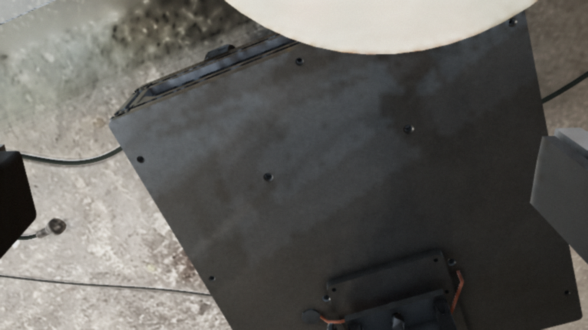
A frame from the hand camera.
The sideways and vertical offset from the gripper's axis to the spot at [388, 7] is 0.020 metres to the right and 0.024 metres up.
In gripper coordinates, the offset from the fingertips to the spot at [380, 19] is 0.019 metres to the right, 0.022 metres up and 0.024 metres forward.
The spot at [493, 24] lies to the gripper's right.
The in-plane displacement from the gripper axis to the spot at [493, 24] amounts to 0.040 metres to the right and 0.021 metres up.
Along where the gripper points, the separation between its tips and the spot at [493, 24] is 0.022 metres.
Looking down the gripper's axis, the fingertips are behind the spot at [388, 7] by 0.024 metres.
